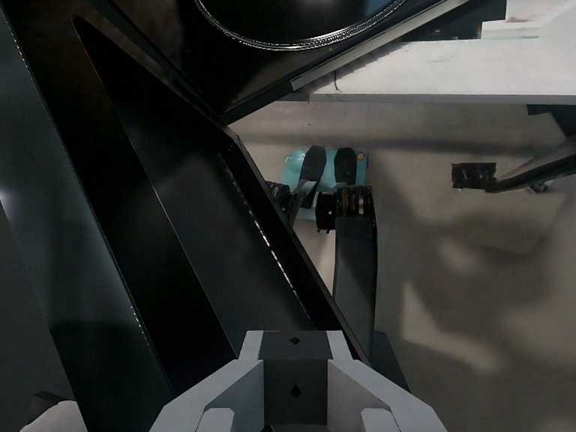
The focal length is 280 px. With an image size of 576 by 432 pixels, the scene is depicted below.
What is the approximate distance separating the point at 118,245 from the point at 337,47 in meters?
0.365

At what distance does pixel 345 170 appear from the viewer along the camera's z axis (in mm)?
1076

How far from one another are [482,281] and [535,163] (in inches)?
18.66

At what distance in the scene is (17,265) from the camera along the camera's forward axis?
1.455m

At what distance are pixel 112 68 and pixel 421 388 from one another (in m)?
1.270

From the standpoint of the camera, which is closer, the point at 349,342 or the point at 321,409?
the point at 321,409

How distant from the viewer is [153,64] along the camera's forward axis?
0.221m

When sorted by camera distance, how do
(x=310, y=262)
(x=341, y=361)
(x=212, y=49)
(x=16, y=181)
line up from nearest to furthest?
(x=341, y=361) → (x=16, y=181) → (x=310, y=262) → (x=212, y=49)

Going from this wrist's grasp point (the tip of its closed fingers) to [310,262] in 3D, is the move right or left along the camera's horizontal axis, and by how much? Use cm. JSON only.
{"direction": "right", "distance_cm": 2.7}

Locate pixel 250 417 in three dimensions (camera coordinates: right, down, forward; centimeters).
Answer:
(-0.9, 4.7, 6.5)

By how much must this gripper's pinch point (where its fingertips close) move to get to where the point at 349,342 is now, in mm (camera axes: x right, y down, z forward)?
(66, 97, 217)

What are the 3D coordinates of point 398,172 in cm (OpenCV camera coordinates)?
(44.2, -17.5, 110.4)

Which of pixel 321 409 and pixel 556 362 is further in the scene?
pixel 556 362

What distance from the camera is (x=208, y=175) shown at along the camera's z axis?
0.270 m

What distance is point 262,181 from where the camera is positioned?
0.370 m

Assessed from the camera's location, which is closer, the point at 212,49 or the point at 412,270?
the point at 212,49

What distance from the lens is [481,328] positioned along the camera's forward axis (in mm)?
997

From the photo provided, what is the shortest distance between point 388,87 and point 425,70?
0.052m

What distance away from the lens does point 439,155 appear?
3.537 ft

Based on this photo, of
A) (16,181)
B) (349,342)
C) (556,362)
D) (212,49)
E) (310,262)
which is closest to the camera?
(16,181)

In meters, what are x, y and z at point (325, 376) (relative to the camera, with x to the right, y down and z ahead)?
(0.009, 0.040, 0.070)

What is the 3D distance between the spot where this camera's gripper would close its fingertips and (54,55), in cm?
14.2

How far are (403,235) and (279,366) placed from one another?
1.107 m

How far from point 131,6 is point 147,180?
212 mm

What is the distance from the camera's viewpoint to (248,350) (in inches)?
2.86

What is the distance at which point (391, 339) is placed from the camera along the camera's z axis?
1055 mm

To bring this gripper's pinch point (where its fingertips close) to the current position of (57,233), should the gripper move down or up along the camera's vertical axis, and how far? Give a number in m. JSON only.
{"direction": "up", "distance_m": 0.038}
